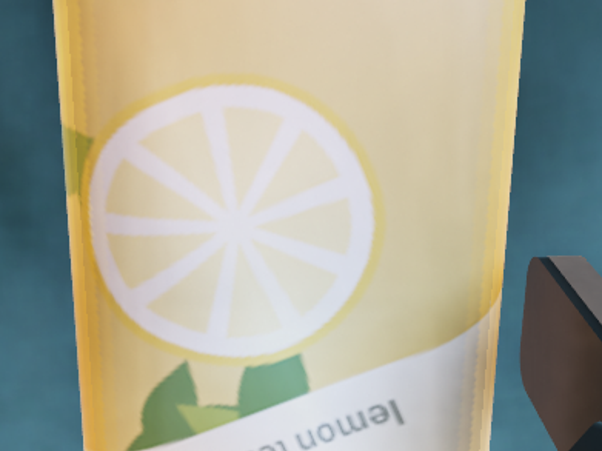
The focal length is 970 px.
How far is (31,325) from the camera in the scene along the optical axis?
0.18m

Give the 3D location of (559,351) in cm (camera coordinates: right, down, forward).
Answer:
(3.5, 1.7, 13.4)

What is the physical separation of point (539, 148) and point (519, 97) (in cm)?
1.0

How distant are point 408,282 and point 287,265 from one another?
1.5cm

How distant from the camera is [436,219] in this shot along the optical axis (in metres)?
0.12

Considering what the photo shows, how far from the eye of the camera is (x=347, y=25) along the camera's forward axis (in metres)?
0.11

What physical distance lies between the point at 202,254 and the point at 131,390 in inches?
0.85

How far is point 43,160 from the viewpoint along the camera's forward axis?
175 millimetres

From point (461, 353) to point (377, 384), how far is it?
0.01 metres

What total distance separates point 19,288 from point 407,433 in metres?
0.09

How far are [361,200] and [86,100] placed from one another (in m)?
0.04

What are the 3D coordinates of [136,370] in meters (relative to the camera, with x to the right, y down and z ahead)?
(-0.021, 0.019, 0.125)

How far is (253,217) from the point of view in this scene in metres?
0.12

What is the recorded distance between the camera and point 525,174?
18.0cm

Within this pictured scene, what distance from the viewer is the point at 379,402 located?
0.418ft

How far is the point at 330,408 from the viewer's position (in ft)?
0.42

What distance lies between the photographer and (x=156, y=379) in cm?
12.5

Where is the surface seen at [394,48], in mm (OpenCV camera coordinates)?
(11, -20, 113)
